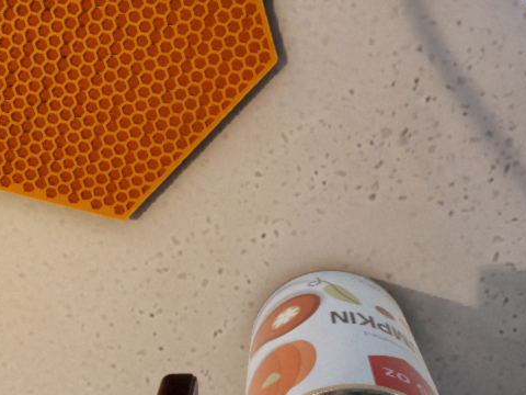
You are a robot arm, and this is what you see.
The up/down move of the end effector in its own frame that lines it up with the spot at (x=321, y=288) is 0.02 meters down.
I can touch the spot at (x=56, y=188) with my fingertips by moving 0.12 meters left, 0.02 meters up and 0.15 meters forward.
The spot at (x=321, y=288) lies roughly 0.13 meters from the fingertips.
